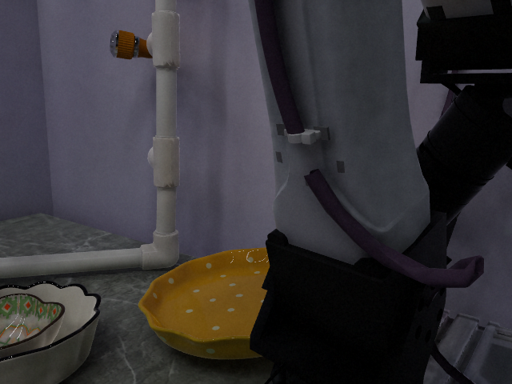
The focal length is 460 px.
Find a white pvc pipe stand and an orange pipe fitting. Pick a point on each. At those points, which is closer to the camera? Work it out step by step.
White pvc pipe stand: pixel (165, 55), depth ≈ 55.2 cm
Orange pipe fitting: pixel (124, 39), depth ≈ 62.5 cm
Compare the depths: 55.2 < 62.5
Answer: white pvc pipe stand
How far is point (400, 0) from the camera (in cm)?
18.4
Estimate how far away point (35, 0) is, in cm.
83.5
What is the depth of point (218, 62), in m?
0.647
